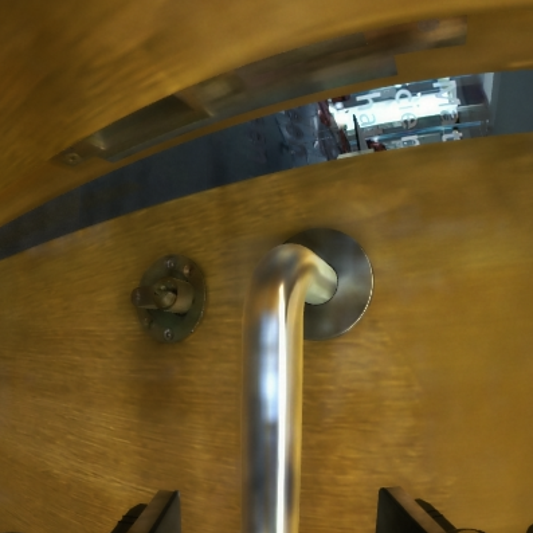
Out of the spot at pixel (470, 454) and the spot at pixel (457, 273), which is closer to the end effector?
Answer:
Out of the spot at pixel (470, 454) and the spot at pixel (457, 273), the TCP is closer to the spot at pixel (470, 454).
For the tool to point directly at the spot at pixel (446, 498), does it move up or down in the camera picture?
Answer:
To point straight at the spot at pixel (446, 498), the robot's hand shifts in its camera picture down.
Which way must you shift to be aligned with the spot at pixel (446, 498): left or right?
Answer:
The spot at pixel (446, 498) lies to the gripper's right.
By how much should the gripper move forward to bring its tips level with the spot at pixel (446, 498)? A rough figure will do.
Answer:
The approach depth from the fingertips to the spot at pixel (446, 498) is about 0.02m.
